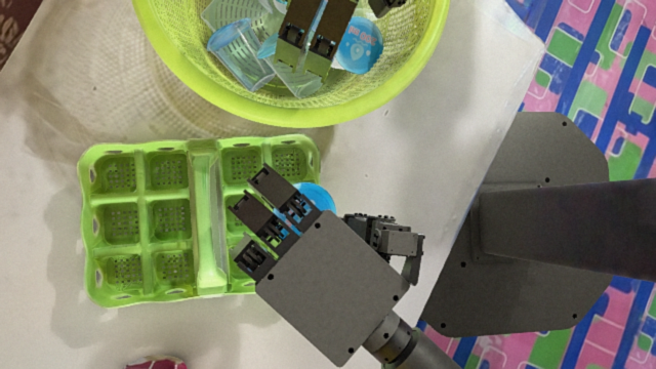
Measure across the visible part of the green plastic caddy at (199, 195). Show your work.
Real size ~ 20.0 cm
Edges: (197, 138), (205, 298)
Size in pixels = sqrt((205 - 197)**2 + (298 - 138)**2) = 160 px
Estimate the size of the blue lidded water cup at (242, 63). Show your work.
Real size ~ 9.1 cm
Edges: (224, 25), (255, 91)
Size in pixels = sqrt((255 - 224)**2 + (91 - 25)**2) = 73 px
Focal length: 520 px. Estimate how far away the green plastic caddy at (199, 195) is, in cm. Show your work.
Depth = focal length * real size / size in pixels = 520 * 20.0 / 160 = 65.0 cm
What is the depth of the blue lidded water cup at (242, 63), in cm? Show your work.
Depth = focal length * real size / size in pixels = 520 * 9.1 / 73 = 64.8 cm
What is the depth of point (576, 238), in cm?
83.5
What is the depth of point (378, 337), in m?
0.44
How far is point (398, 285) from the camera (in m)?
0.45
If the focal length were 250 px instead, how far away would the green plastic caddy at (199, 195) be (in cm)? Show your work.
Depth = focal length * real size / size in pixels = 250 * 20.0 / 160 = 31.2 cm
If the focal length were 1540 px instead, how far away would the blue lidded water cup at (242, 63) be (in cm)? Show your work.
Depth = focal length * real size / size in pixels = 1540 * 9.1 / 73 = 192.0 cm
